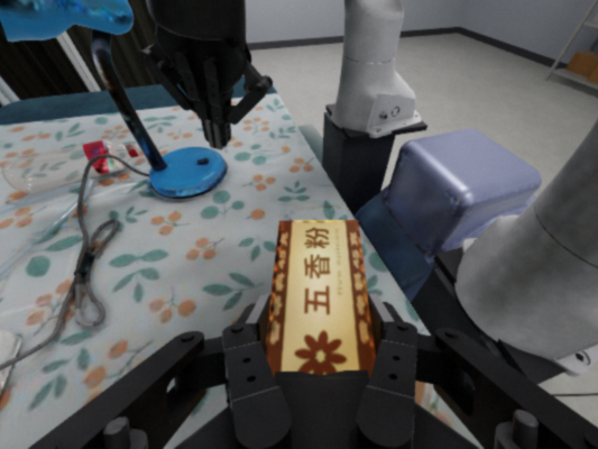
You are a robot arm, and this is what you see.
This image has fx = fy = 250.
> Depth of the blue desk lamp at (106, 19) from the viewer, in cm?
That's 33.6 cm.
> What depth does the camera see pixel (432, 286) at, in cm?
Looks like 36.0 cm.
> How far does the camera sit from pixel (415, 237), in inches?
About 21.6 in.
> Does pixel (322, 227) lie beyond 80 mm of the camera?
yes
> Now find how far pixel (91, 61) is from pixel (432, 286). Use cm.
Close to 168.5 cm.
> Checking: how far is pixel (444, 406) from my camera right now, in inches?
It's about 9.6 in away.
